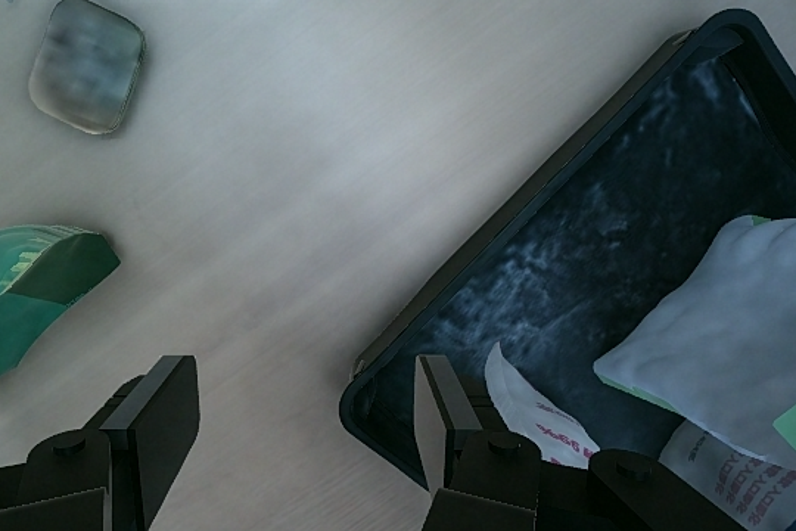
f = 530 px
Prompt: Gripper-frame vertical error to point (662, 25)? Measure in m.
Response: Move 0.118 m up.

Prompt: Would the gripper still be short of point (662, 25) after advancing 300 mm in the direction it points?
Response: no

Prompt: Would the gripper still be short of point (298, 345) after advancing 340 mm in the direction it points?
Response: no

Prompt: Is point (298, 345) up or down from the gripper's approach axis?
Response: Go down.

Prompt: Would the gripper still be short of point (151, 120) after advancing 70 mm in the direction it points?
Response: yes

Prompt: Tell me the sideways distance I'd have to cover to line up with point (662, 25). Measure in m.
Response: Looks like 0.173 m to the right.

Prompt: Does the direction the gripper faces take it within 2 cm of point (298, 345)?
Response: no

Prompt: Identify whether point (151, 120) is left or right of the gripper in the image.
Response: Left, as far as I can tell.

